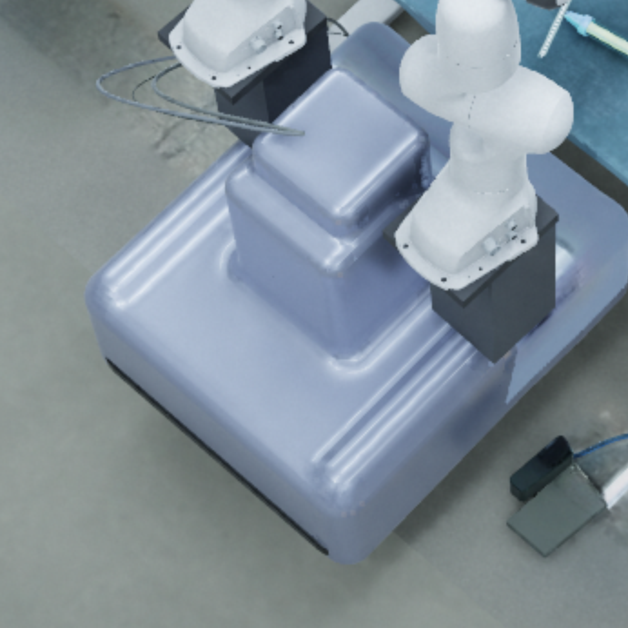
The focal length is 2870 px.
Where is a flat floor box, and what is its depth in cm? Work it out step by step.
Location: (561, 516)
Edge pixels: (511, 529), (582, 472)
Apparent size = √((582 − 511)² + (529 − 472)²) = 91 px
Actual size ≈ 15.8 cm
Distance from the camera = focal length × actual size ÷ apparent size = 2870 × 15.8 ÷ 91 = 498.3 cm
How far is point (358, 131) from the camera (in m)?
4.360
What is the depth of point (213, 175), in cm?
474.6
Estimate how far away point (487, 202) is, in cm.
417.2
